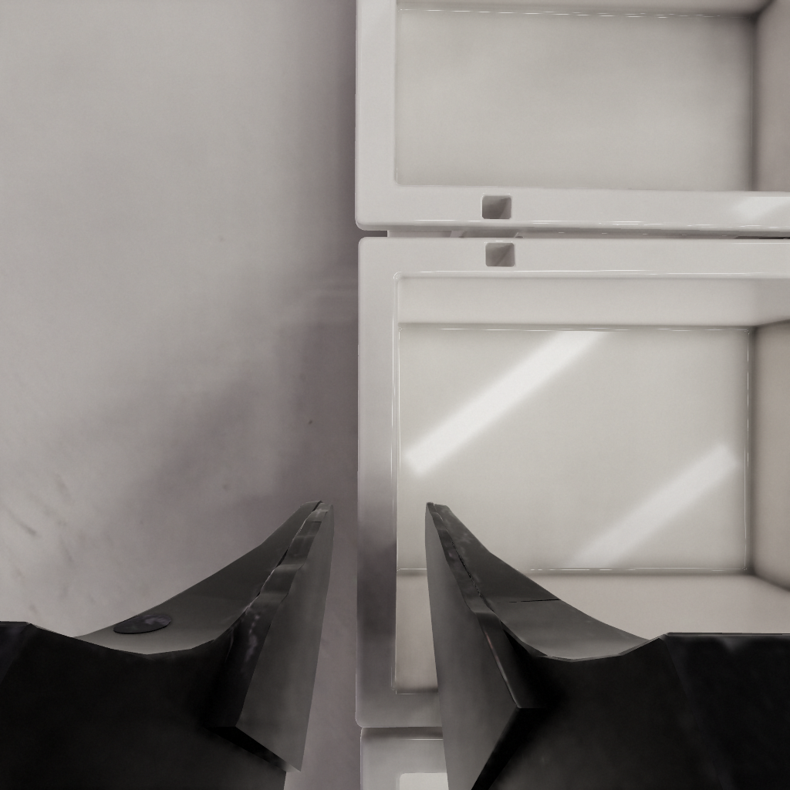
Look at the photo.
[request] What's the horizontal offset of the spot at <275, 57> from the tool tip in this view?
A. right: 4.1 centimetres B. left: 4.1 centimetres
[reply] B
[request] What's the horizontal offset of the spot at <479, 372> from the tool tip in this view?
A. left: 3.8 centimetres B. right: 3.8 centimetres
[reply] B
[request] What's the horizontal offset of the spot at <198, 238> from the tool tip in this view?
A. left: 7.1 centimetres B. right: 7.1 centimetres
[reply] A
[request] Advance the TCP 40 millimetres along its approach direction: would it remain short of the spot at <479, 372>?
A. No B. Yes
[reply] B
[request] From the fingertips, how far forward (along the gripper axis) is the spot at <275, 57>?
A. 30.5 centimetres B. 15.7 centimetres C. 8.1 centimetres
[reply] B
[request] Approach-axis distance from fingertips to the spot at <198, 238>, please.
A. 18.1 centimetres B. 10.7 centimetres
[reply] B
